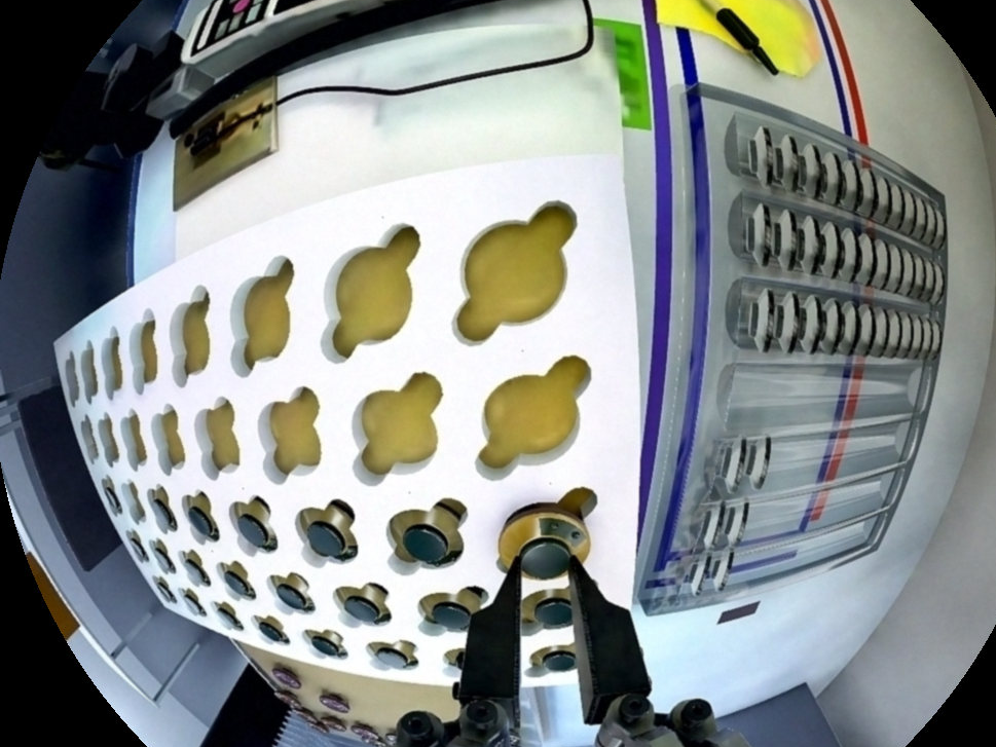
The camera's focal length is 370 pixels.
**How far forward is the small tan plate seen at column 249, row 141, measured from the fingertips along where the gripper points? Reply in plain English.**
The small tan plate seen at column 249, row 141 is 7.4cm ahead.

**Tell me how to nudge the arm so it's aiming right at the small tan plate seen at column 249, row 141. Reply in plain English.**
Move the gripper 17.2cm left and 19.1cm up.

